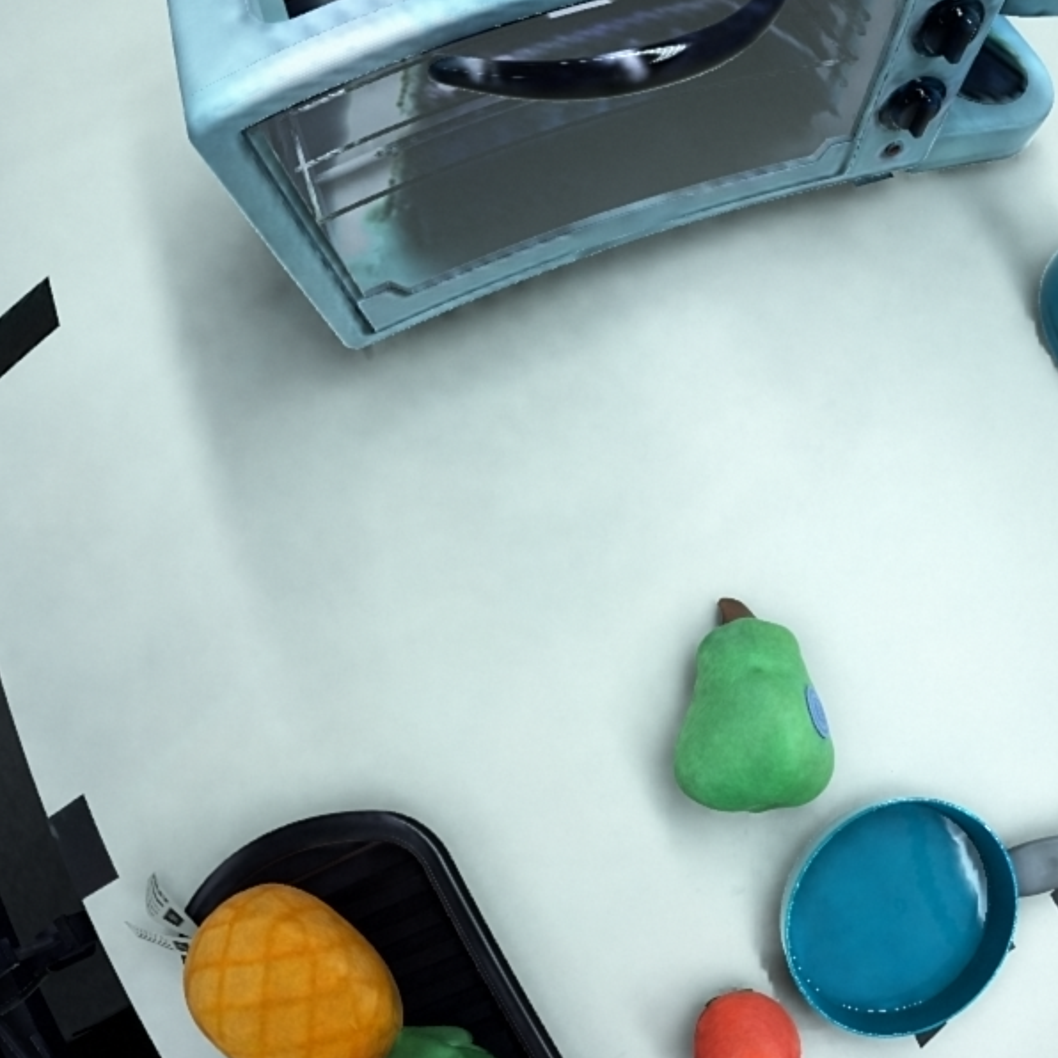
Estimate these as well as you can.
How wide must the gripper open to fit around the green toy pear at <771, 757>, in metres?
About 0.059m.
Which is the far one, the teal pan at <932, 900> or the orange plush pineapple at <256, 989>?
The teal pan, by depth.
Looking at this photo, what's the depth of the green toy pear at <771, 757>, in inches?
Around 11.7in.
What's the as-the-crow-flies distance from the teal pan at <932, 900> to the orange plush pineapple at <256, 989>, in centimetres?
That's roughly 30.6cm.
